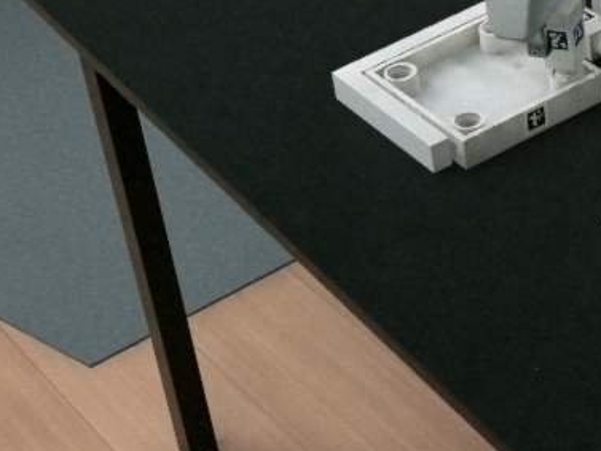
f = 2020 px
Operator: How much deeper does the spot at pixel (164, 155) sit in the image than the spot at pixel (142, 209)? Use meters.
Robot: 0.83 meters
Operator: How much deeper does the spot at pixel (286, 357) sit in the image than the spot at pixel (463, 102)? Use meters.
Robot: 0.90 meters
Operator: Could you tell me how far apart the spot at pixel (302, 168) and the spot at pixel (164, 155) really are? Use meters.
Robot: 1.39 meters
